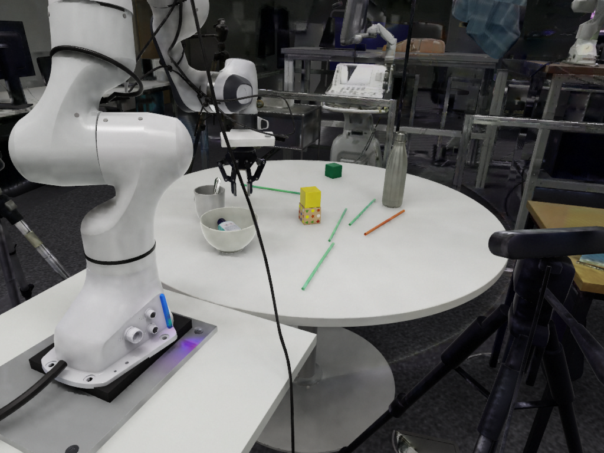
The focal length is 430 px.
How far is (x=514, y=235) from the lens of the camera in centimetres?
48.2

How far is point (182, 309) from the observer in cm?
89.2

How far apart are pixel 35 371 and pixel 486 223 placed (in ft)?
4.056

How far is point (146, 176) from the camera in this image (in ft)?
2.088

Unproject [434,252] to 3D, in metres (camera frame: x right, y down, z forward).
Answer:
(0.358, 0.071, 1.163)

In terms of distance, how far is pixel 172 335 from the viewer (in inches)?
29.71

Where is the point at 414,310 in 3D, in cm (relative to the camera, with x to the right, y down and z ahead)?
(24.0, 17.9, 91.5)

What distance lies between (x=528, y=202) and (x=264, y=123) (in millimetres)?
1010

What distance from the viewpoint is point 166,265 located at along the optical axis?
1.053 meters

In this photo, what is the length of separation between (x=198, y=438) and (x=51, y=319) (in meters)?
0.436

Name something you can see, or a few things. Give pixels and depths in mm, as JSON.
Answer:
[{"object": "yellow cube", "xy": [314, 198], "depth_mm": 1274}, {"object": "silver metal bottle", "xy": [393, 179], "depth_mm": 1406}, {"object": "puzzle cube", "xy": [314, 217], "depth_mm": 1300}]

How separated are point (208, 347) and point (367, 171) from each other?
1224mm

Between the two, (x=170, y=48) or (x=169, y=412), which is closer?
(x=169, y=412)

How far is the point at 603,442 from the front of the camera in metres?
1.500

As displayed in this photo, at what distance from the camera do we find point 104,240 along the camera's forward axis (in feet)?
2.168

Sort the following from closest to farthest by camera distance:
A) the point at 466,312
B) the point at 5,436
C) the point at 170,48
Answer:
the point at 5,436 < the point at 170,48 < the point at 466,312

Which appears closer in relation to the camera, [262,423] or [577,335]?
[577,335]

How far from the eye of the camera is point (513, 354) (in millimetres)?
551
